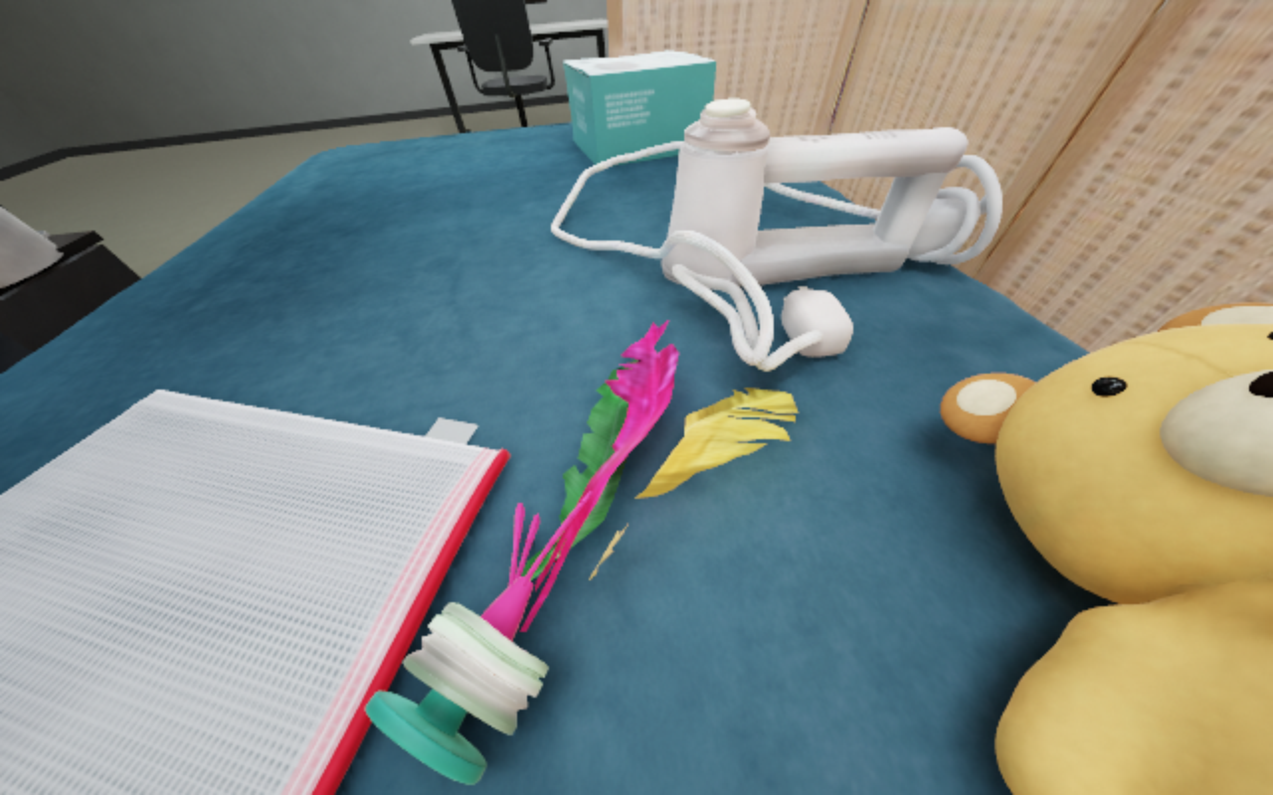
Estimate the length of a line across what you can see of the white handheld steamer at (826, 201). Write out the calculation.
Physical span ≈ 21.7 cm
Opposite edges: (676, 181), (998, 224)
Span in pixels = √((998 - 676)² + (224 - 181)²) = 325 px
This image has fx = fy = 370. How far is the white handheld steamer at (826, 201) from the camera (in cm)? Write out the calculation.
Distance from the camera = focal length × physical span / span in pixels = 370 × 21.7 / 325 = 24.7 cm
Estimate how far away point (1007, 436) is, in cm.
13.8
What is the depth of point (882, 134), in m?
0.24
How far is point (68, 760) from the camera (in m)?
0.12
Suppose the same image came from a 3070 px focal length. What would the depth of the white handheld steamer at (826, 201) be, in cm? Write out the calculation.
Distance from the camera = focal length × physical span / span in pixels = 3070 × 21.7 / 325 = 205.0 cm
